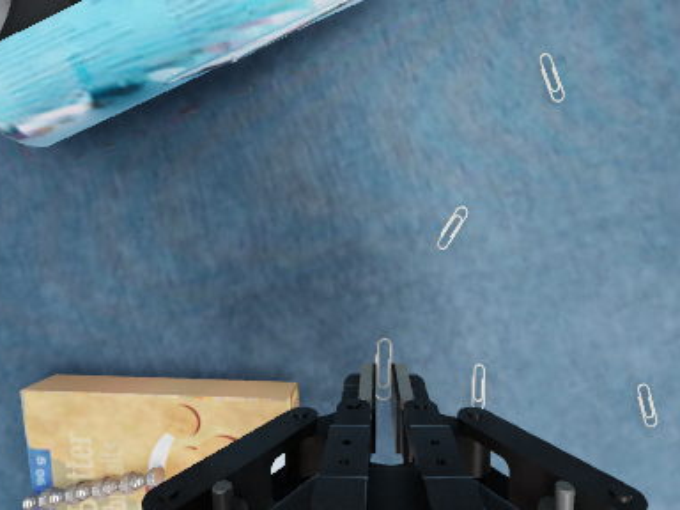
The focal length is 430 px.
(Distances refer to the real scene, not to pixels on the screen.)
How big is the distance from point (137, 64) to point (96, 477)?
0.23 metres

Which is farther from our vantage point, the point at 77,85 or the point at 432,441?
the point at 77,85

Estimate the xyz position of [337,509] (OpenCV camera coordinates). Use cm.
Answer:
(0.0, 5.5, 9.5)

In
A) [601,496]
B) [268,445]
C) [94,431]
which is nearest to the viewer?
[601,496]

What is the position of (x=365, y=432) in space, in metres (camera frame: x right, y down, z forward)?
(0.008, 0.053, 0.128)

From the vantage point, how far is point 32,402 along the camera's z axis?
26.5cm

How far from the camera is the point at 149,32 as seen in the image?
21.3 centimetres

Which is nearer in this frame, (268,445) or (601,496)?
(601,496)

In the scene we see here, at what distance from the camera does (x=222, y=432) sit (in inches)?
10.03

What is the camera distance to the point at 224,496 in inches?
4.47

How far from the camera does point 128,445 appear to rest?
0.26 meters

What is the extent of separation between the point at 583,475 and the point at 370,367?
0.09m

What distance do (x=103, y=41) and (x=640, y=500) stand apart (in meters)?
0.27

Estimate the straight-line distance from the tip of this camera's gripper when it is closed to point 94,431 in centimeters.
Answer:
18.1

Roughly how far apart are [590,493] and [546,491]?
13 mm

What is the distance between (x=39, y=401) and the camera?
264mm

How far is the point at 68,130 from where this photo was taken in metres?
0.25

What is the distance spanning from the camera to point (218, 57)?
0.762 ft

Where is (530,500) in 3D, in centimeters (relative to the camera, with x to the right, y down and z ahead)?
(5.5, 7.0, 12.1)

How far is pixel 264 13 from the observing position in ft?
0.71

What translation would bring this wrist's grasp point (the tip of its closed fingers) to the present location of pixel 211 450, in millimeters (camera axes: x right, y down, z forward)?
(-93, 53, 65)

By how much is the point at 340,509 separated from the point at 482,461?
0.222ft

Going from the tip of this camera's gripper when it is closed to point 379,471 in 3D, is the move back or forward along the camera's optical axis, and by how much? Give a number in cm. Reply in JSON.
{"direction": "back", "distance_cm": 7.2}

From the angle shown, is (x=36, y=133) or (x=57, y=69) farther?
(x=36, y=133)

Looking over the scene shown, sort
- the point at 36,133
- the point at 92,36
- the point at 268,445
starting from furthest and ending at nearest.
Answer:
the point at 36,133 → the point at 92,36 → the point at 268,445

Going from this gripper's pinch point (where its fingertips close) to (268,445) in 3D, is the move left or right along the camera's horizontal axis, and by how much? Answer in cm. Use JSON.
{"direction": "left", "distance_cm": 4.1}

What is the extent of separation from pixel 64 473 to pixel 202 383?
0.09 meters
